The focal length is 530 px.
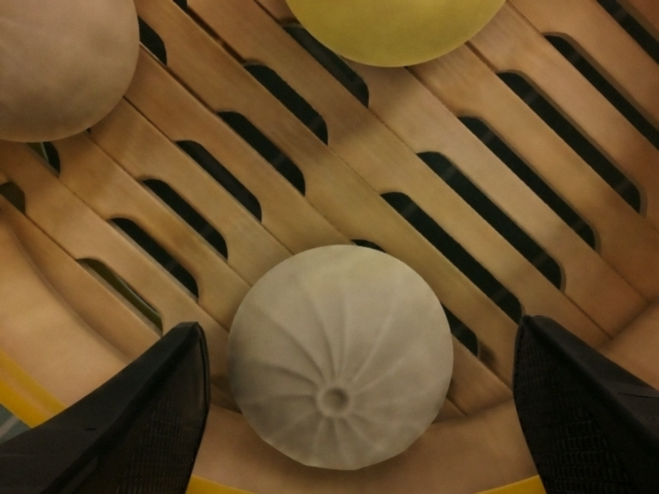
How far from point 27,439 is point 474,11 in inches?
4.13

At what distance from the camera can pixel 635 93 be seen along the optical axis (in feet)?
0.43

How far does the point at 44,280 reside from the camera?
0.478ft

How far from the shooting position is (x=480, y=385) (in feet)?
0.47

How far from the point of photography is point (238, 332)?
0.11 metres

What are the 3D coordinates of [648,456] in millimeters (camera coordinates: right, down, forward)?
(41, 27, 67)

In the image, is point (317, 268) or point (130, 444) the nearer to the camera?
point (130, 444)

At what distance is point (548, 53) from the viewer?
13.2 cm

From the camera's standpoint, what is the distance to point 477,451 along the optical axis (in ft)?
0.42

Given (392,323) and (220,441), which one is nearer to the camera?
(392,323)

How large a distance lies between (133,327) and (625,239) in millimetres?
134

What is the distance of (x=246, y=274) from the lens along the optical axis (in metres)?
0.14

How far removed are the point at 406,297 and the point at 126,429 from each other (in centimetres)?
5.9

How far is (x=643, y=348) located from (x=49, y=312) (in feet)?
0.49

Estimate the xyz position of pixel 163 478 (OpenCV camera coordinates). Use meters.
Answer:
(-0.028, 0.040, 0.090)

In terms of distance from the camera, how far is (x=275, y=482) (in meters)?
0.12

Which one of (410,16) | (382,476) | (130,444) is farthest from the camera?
(382,476)

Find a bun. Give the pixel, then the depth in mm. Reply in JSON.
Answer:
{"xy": [305, 372], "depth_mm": 103}
